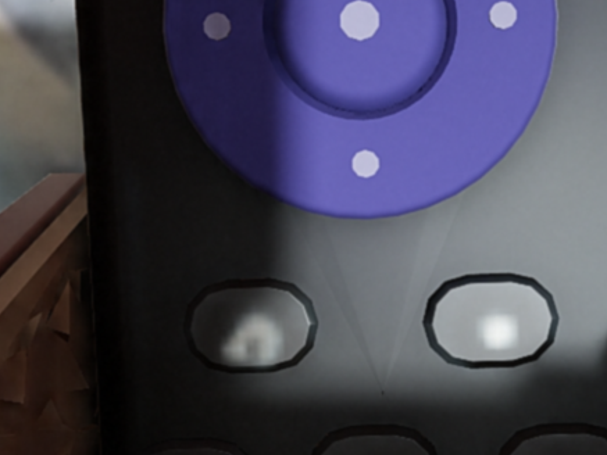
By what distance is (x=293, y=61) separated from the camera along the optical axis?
2.17 inches

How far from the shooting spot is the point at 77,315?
6.0 cm

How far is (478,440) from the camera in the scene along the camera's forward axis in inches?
2.22

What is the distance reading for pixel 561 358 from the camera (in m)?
0.056

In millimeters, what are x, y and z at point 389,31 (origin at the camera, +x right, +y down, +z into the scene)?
(6, -13, 54)

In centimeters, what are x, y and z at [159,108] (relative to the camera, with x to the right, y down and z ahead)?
(-1.0, -0.8, 5.7)

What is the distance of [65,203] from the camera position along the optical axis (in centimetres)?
6.4

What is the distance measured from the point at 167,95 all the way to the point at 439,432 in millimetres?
29

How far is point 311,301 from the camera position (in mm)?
57

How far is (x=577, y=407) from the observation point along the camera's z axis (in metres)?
0.056

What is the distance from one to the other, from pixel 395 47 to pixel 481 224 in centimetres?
1.3

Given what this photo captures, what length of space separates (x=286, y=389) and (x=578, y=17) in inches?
1.25

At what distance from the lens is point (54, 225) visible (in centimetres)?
6.1

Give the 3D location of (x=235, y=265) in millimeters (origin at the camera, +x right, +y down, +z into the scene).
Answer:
(-5, 3, 57)

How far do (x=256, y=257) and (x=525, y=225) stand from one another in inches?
0.72

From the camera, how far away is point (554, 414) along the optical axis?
56 mm
